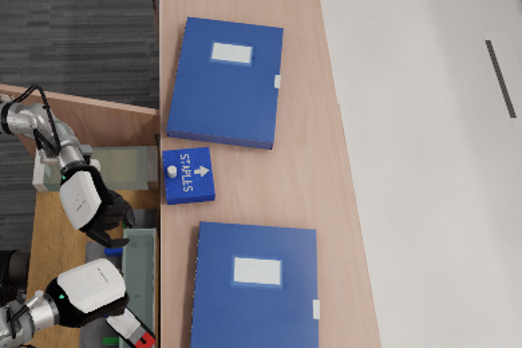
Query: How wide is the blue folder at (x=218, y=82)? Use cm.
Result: 23.3 centimeters.
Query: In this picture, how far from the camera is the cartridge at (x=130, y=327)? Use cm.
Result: 85.3 centimeters.
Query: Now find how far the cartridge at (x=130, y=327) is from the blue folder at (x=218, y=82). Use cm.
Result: 56.4 centimeters.
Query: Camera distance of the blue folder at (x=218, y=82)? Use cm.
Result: 102.5 centimeters.
